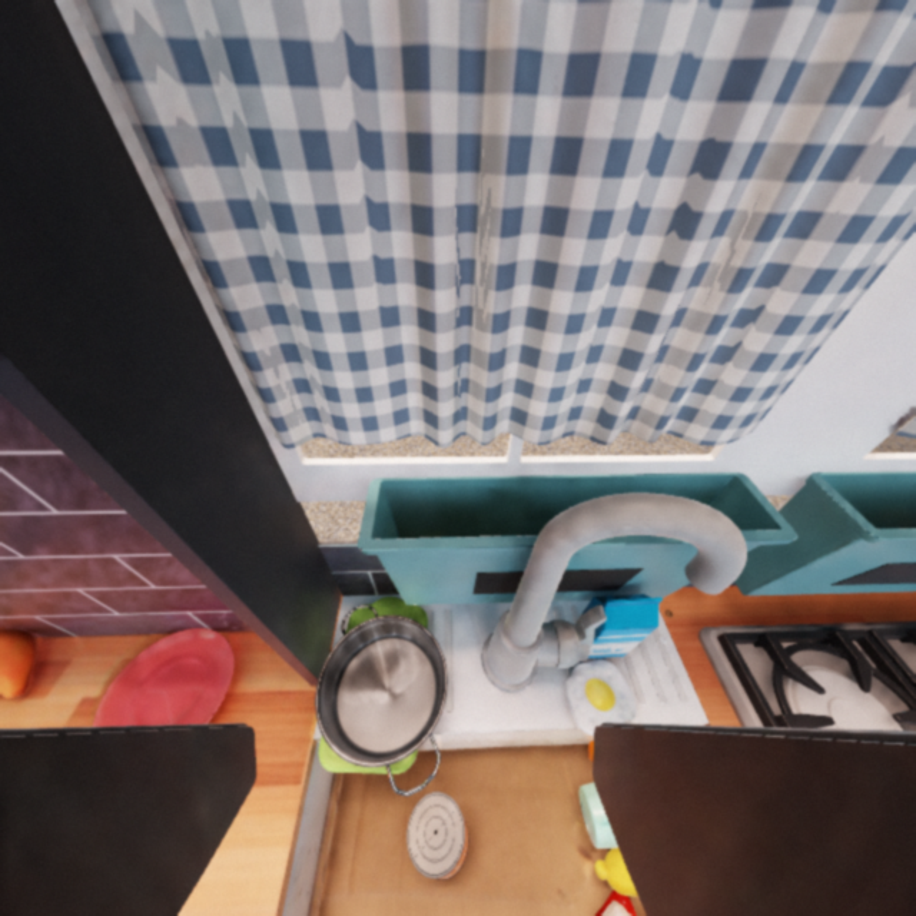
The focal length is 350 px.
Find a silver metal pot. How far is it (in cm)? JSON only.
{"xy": [400, 669], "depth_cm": 29.5}
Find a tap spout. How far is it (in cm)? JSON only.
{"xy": [521, 627], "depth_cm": 23.3}
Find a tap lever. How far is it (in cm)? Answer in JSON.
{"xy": [576, 641], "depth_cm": 27.1}
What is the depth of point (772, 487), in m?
0.25
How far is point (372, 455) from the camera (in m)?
1.25
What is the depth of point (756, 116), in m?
0.11
